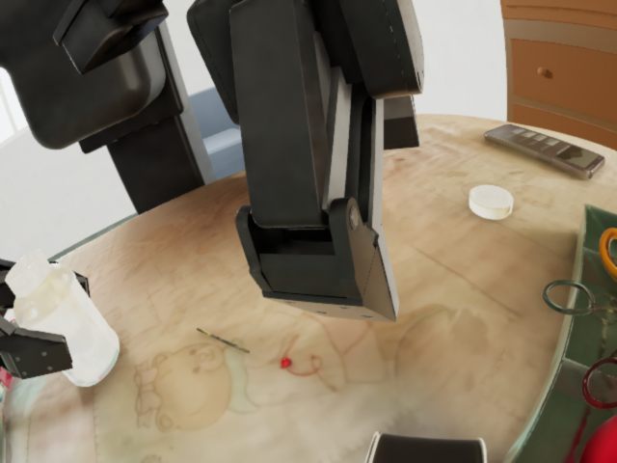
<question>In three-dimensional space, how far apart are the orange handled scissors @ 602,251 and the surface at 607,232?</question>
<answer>Around 1.6 cm.</answer>
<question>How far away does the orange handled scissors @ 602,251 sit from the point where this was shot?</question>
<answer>Around 13.4 cm.</answer>
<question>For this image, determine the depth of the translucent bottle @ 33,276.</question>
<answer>Around 13.8 cm.</answer>
